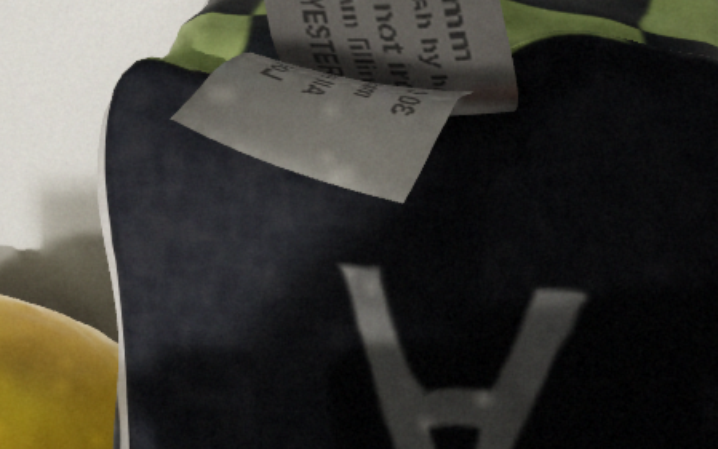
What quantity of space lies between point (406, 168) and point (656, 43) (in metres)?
0.063

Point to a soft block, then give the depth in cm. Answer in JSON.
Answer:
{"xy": [515, 234], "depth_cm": 16.3}

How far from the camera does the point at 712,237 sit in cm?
16.1

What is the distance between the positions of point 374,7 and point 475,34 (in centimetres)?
1.0

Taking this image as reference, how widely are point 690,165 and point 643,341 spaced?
20 mm

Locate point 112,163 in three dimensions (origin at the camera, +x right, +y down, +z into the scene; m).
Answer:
(-0.027, -0.007, 0.166)

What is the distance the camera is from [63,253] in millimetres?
253

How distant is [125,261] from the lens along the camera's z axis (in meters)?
0.168

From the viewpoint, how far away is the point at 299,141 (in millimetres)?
135

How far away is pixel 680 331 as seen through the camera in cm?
16.4

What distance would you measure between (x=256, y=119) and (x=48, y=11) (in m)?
0.113

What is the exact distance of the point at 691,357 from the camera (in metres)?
0.165

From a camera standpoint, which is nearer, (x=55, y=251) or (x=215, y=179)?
(x=215, y=179)

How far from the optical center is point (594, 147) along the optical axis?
0.162 metres

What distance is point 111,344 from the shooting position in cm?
23.5

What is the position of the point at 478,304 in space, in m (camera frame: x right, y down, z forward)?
(0.013, 0.009, 0.164)
